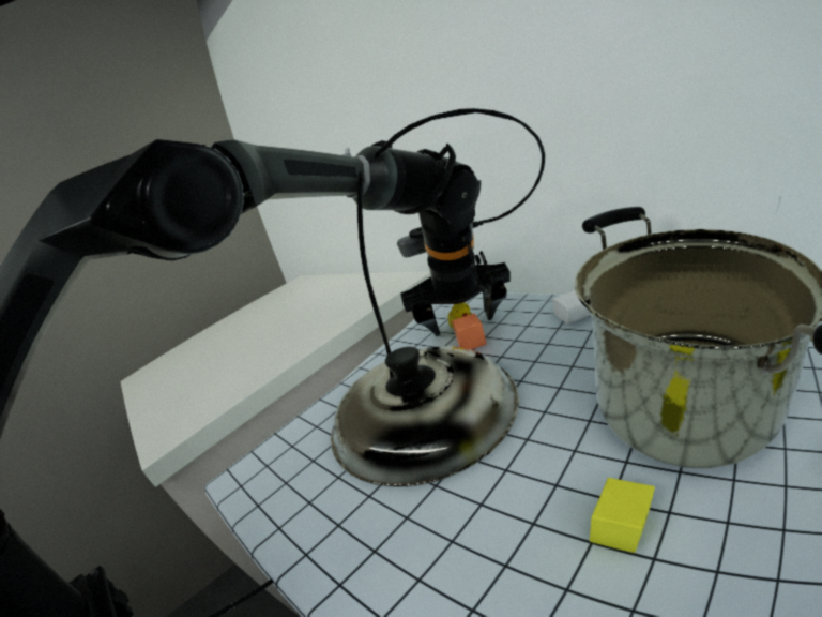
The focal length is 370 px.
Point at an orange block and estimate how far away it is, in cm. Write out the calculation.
Pixel: (475, 337)
Opposite edges: (464, 317), (474, 348)
Apparent span = sqrt((474 - 464)^2 + (348 - 317)^2) = 33 px
True span ≈ 4.3 cm
Depth = focal length * true span / apparent span = 370 * 4.3 / 33 = 48.2 cm
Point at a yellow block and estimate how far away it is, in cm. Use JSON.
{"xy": [615, 499], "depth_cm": 18.9}
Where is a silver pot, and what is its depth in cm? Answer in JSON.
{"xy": [739, 318], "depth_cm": 28.3}
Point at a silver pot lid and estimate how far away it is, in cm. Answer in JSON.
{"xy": [465, 410], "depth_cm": 32.1}
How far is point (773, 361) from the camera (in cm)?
14.8
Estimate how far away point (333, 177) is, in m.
0.263
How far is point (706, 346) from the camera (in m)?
0.158
